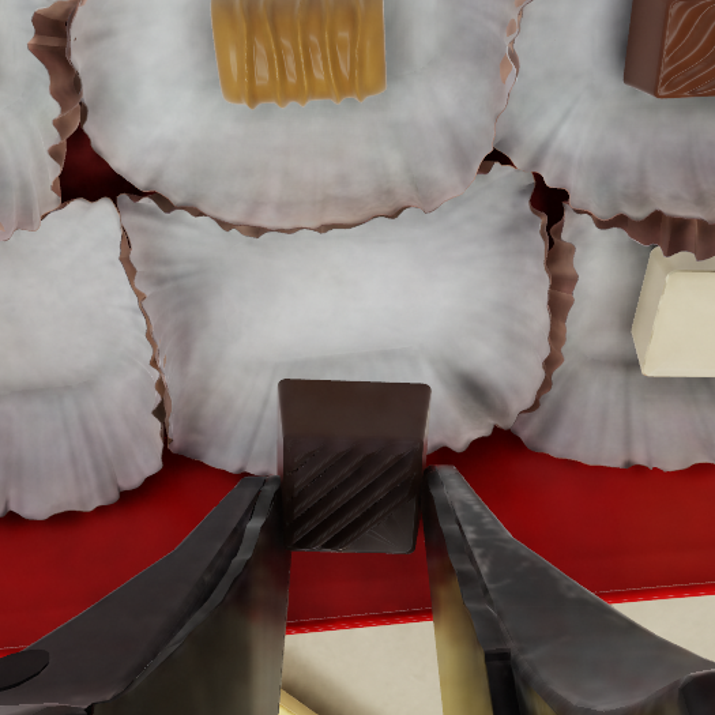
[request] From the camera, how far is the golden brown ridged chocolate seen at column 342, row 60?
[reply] 14.7 cm.
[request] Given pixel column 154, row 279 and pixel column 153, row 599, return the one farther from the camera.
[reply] Pixel column 154, row 279.
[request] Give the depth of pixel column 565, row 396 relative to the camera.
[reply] 20.5 cm.
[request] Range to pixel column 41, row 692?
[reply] 7.1 cm.
